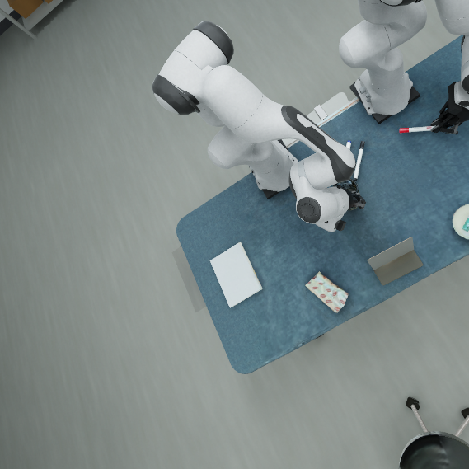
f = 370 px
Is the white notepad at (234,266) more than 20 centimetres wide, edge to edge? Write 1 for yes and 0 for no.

0

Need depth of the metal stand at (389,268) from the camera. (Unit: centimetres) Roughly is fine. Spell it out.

one hundred twenty-four centimetres

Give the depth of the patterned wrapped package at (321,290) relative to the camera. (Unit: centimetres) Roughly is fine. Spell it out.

one hundred twenty-seven centimetres

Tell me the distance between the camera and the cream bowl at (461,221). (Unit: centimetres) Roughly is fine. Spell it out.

one hundred nineteen centimetres

